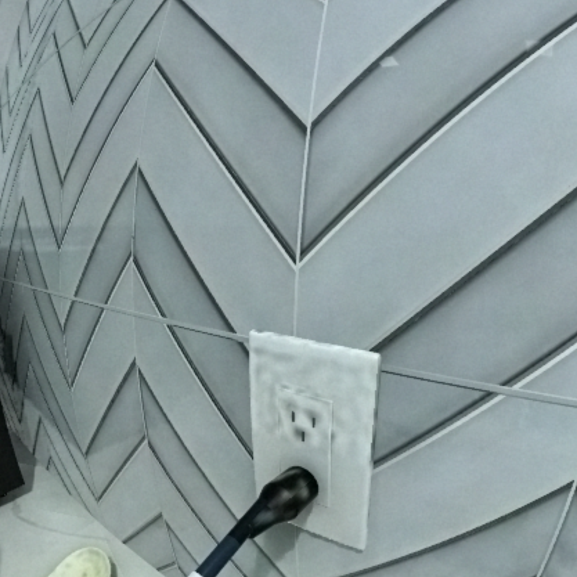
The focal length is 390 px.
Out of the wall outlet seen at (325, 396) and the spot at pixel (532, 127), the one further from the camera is the wall outlet seen at (325, 396).
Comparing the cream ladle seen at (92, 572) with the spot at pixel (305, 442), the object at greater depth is the cream ladle seen at (92, 572).
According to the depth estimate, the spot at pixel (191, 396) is 255 millimetres from the camera.
